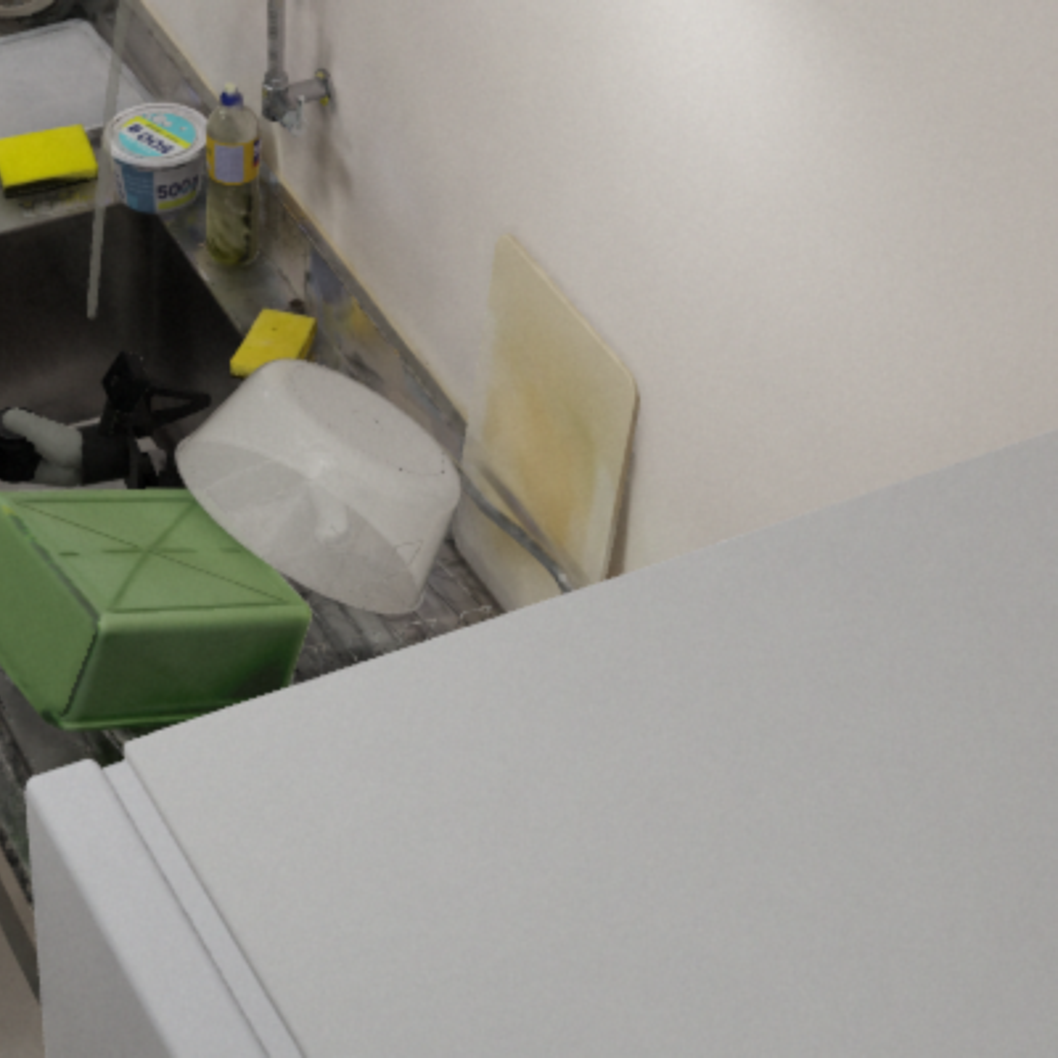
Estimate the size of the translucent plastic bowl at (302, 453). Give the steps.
Physical size ≈ 24.5 cm
Opposite edges: (217, 407), (438, 555)
Size in the image = sqrt((438 - 217)^2 + (555 - 407)^2) = 266 px
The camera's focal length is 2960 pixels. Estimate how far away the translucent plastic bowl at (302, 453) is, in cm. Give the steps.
Distance from the camera = focal length * physical size / size in the image = 2960 * 24.5 / 266 = 272.6 cm
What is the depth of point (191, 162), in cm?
331.9
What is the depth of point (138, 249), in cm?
342.4
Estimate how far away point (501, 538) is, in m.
2.840
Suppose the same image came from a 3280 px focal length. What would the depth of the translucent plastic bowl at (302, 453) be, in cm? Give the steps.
Distance from the camera = focal length * physical size / size in the image = 3280 * 24.5 / 266 = 302.1 cm
